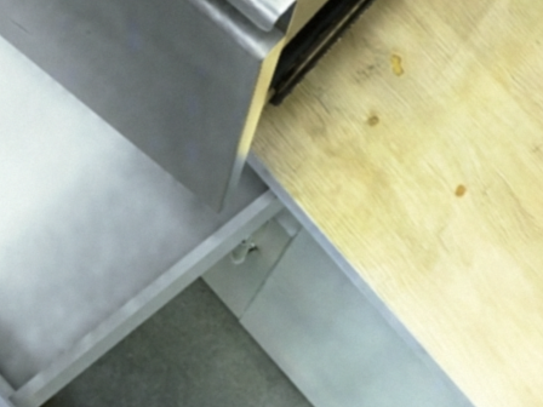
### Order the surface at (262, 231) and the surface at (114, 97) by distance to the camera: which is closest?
the surface at (114, 97)

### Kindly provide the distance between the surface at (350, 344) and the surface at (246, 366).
61.6 centimeters

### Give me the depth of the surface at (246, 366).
150.9 centimeters

